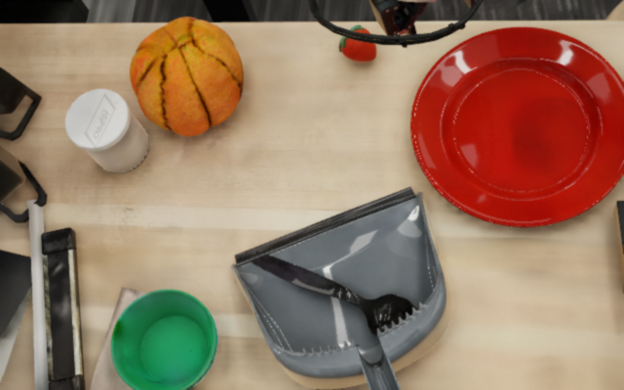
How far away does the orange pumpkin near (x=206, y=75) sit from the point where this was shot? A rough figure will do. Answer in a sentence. Along the camera's viewing axis, the orange pumpkin near (x=206, y=75) is 106 centimeters out.
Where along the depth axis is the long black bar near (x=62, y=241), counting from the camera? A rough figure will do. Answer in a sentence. In this image, the depth of the long black bar near (x=62, y=241) is roughly 110 centimeters.
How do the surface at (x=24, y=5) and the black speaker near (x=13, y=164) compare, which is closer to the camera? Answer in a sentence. Of the surface at (x=24, y=5) and the black speaker near (x=13, y=164), nearest the camera position is the black speaker near (x=13, y=164).
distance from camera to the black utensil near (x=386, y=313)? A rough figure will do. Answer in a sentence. In this image, the depth of the black utensil near (x=386, y=313) is roughly 102 centimeters.
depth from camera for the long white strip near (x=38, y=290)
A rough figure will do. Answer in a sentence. The z-distance from the camera to the long white strip near (x=38, y=290) is 109 centimeters.
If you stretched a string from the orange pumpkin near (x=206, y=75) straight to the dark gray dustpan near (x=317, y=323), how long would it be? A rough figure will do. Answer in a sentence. distance from the orange pumpkin near (x=206, y=75) to the dark gray dustpan near (x=317, y=323) is roughly 32 centimeters
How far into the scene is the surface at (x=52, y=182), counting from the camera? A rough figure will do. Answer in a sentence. Relative to the camera, the surface at (x=52, y=182) sits at a depth of 115 centimeters.
